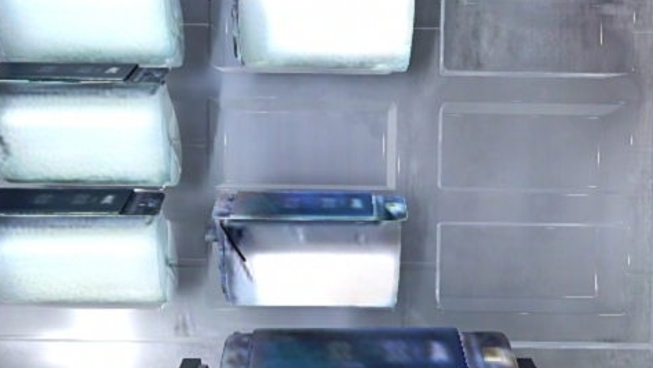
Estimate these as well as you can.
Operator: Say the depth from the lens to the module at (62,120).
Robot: Roughly 20.5 centimeters.
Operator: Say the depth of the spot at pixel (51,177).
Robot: Roughly 21.6 centimeters.
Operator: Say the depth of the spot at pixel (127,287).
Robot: Roughly 21.0 centimeters.
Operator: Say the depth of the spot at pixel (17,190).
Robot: Roughly 20.9 centimeters.
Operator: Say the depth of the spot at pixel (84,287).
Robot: Roughly 21.0 centimeters.
